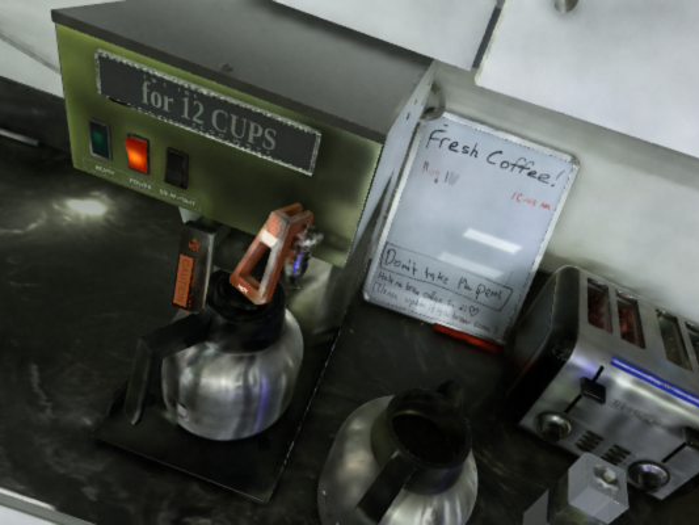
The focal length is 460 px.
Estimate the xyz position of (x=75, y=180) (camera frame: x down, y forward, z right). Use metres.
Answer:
(-0.155, 0.901, -0.516)

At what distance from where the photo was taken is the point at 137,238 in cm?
81.6

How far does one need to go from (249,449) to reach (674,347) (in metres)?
0.634

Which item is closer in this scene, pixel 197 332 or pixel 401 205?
pixel 197 332

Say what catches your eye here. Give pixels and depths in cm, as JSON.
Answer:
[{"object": "silver coffee pot", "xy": [261, 370], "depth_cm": 51.1}, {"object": "whiteboard sign", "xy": [496, 227], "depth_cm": 78.2}]

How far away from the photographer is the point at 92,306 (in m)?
0.679

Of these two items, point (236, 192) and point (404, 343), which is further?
point (404, 343)

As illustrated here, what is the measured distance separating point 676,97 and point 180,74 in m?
0.394

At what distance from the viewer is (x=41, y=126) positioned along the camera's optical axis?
0.950 metres

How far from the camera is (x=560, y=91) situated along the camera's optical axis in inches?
15.21

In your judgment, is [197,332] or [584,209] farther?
[584,209]

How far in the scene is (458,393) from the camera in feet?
1.682

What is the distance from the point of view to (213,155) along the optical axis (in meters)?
0.315

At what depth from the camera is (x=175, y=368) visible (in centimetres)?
50.8

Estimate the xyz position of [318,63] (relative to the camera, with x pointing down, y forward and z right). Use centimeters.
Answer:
(-14.9, 34.6, -2.3)

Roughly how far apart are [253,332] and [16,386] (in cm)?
30.6

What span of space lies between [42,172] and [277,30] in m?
0.722

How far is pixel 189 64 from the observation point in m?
0.282
